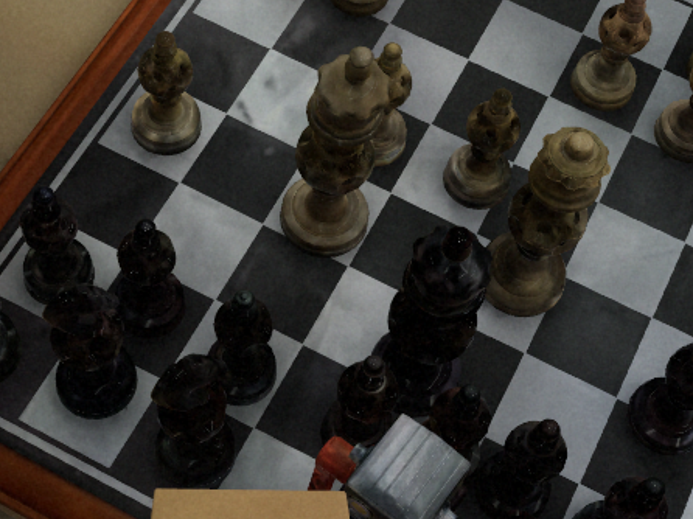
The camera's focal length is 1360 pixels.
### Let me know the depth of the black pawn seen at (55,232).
Somewhere near 49.3 centimetres.

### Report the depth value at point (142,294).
Looks like 51.8 centimetres.

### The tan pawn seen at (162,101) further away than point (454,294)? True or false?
true

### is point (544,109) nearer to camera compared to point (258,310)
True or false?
false

